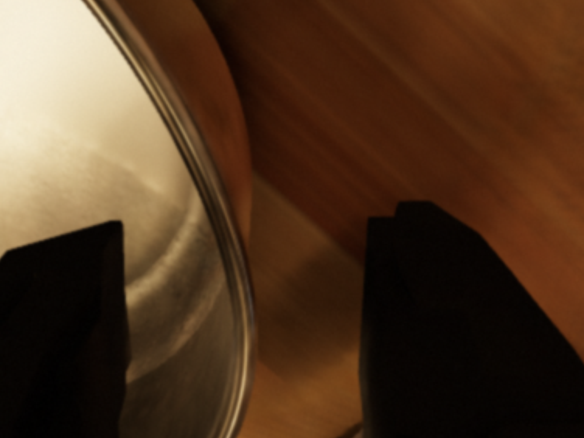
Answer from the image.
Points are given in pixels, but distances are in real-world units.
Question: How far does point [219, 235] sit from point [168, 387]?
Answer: roughly 2.1 inches

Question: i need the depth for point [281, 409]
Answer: roughly 6.6 inches

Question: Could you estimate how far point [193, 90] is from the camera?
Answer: roughly 4.1 inches

